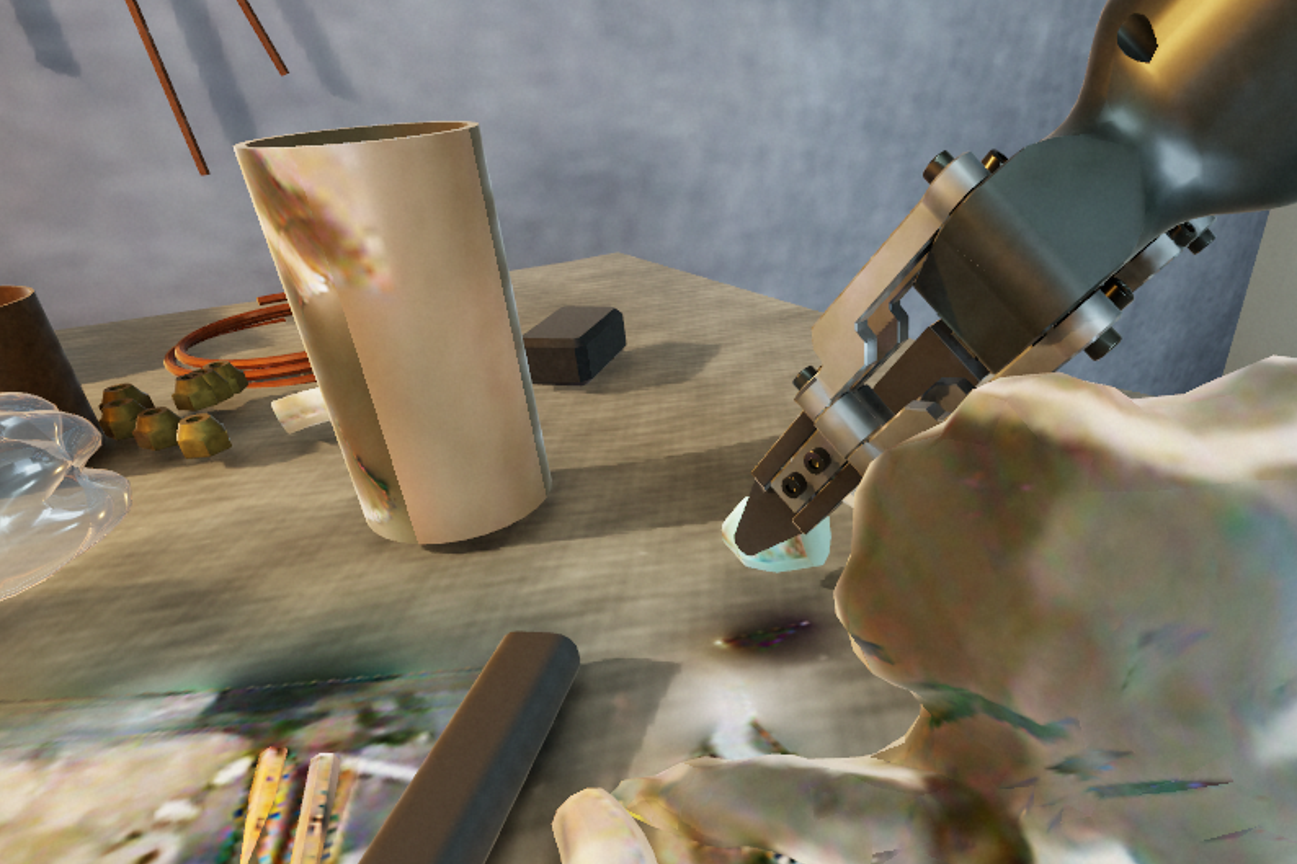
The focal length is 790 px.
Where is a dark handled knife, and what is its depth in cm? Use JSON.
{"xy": [490, 737], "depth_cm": 17.8}
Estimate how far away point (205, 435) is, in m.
0.35
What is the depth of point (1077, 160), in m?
0.12
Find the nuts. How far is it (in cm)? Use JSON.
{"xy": [134, 422], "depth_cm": 37.9}
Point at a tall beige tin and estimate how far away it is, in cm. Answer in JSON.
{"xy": [381, 306], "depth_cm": 24.1}
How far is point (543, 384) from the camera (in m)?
0.46
